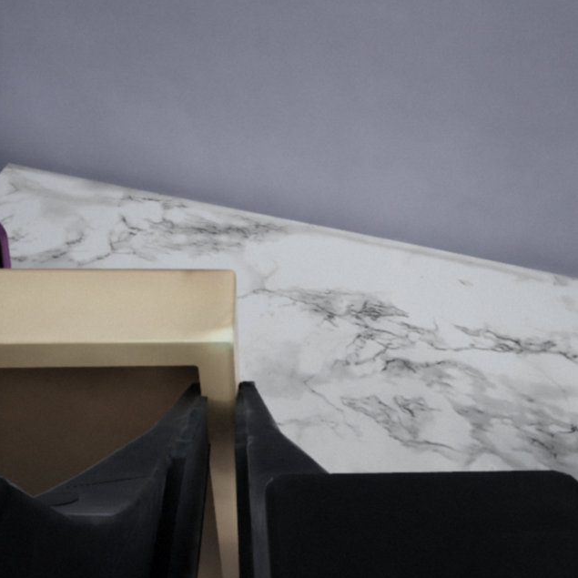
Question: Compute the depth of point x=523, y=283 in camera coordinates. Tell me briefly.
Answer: Its depth is about 51.1 cm.

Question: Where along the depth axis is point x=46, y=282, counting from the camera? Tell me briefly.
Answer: Depth: 12.9 cm.

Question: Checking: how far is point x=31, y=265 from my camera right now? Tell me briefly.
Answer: Point x=31, y=265 sits about 51.6 cm away.

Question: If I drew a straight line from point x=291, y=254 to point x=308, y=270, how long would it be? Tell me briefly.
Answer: My estimate is 2.4 cm.

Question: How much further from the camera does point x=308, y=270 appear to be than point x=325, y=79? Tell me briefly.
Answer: Close to 9.0 cm.

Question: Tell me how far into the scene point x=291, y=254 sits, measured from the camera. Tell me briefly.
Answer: I'd estimate 52.8 cm.

